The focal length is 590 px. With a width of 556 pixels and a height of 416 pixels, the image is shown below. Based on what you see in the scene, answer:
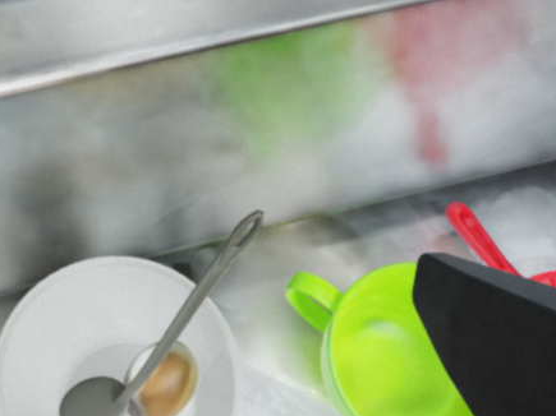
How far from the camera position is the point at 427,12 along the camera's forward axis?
172 millimetres

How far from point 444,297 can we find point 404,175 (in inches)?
11.70

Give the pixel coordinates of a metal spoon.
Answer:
(81, 410)

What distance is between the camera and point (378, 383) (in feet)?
1.327

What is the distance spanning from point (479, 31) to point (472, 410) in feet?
0.448

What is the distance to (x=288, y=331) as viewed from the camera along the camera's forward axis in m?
0.408

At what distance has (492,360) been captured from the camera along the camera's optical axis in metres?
0.097

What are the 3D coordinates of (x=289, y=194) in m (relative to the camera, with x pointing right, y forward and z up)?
(0.004, 0.345, 0.008)

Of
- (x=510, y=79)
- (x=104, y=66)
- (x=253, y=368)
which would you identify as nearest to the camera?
(x=104, y=66)

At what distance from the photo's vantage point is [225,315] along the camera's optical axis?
402mm

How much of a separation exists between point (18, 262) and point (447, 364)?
0.801 ft

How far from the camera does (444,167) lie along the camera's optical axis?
0.415m

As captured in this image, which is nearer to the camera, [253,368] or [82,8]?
[82,8]

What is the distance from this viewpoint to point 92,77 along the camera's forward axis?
5.23 inches

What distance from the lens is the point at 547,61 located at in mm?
263

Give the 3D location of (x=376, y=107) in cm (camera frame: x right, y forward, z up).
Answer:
(3.6, 24.2, 3.9)

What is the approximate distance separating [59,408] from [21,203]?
19.7cm
